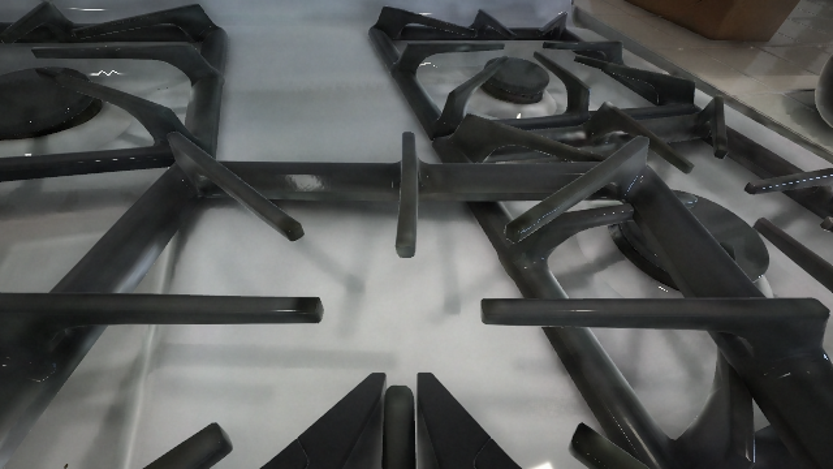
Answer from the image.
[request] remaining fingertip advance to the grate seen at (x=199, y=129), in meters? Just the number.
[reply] 0.142
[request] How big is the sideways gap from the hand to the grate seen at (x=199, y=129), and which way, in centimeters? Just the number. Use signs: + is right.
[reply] -13.2
